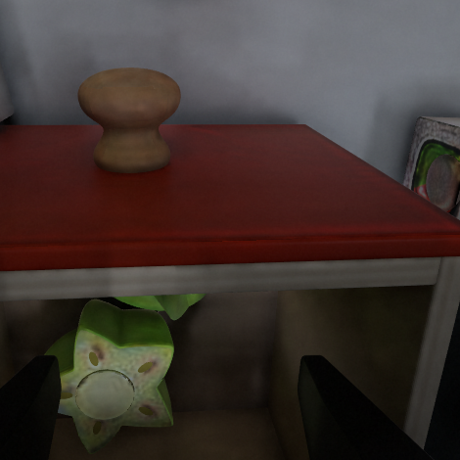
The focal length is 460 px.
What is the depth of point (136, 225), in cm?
7.8
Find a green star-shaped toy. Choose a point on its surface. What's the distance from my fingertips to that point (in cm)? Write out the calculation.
Where the fingertips would meet: at (179, 375), depth ≈ 9.7 cm
Green star-shaped toy: at (105, 339), depth ≈ 14.5 cm
Forward = object depth − fingertip depth = 14.5 − 9.7 = 4.8 cm
Right of the fingertips ≈ -2.4 cm
Down from the fingertips ≈ 0.8 cm
Distance = √(forward² + right² + down²) = √(4.8² + (-2.4)² + 0.8²) = 5.4 cm
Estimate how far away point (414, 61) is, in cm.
15.9
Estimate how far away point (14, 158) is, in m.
0.12
